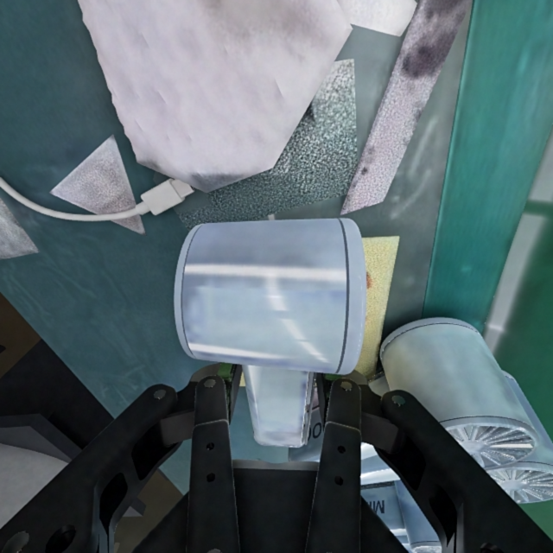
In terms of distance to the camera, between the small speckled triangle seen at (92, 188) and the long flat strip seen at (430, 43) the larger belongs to the small speckled triangle.
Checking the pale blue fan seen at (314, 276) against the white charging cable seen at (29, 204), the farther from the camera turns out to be the white charging cable.
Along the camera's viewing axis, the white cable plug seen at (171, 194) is 4.8 inches out.
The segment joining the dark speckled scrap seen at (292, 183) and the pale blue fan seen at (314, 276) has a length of 2.4 inches.
